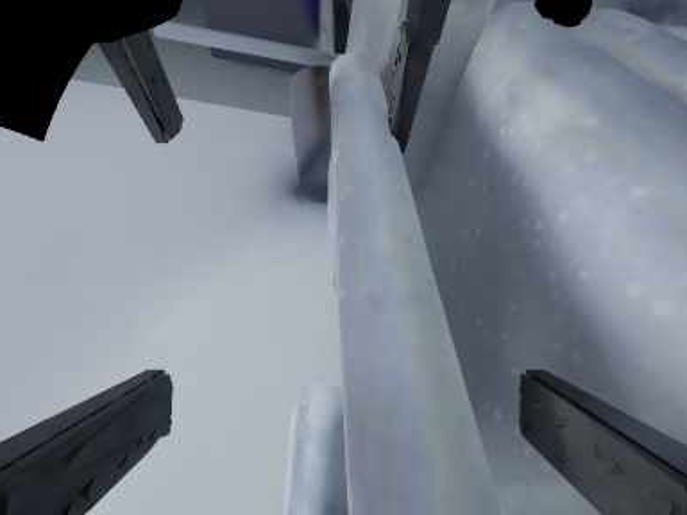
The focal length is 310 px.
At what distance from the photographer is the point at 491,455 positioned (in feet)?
0.383

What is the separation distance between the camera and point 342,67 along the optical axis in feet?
0.500

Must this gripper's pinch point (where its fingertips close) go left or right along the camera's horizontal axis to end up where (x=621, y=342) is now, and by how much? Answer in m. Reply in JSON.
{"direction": "right", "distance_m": 0.067}

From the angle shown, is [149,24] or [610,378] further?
[610,378]

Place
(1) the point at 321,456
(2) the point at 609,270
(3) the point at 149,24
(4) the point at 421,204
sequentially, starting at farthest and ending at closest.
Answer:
1. (1) the point at 321,456
2. (4) the point at 421,204
3. (2) the point at 609,270
4. (3) the point at 149,24

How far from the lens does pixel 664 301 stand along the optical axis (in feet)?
0.215

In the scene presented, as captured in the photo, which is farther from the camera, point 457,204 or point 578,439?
point 457,204

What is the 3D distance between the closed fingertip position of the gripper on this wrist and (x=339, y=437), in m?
0.223

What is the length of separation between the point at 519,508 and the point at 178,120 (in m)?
0.187

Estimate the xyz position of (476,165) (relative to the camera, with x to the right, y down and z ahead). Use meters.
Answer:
(0.065, -0.045, 0.148)

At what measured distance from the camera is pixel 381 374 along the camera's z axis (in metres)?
0.062

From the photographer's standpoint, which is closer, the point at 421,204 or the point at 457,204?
the point at 457,204

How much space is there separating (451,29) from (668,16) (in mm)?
127

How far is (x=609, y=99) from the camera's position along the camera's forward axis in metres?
0.095

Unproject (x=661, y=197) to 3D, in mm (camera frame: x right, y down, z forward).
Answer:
(78, -15, 73)

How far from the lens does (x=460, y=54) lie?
16.1 centimetres

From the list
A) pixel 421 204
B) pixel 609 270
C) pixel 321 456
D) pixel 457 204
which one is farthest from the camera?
pixel 321 456

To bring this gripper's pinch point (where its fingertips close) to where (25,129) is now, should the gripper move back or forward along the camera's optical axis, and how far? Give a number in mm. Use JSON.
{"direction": "back", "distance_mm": 64}

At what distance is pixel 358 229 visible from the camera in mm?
88

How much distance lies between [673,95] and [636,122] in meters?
0.051

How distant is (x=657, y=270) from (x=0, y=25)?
0.102 metres

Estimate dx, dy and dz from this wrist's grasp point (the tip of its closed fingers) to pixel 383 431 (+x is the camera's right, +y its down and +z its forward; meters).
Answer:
(0.007, -0.004, -0.020)

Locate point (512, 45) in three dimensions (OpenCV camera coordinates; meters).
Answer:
(0.075, -0.093, 0.134)

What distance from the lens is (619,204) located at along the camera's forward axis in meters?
0.079

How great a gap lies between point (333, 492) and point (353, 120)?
10.53 inches

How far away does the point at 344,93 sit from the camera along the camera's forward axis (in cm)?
13.6

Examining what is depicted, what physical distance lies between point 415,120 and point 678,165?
133 mm
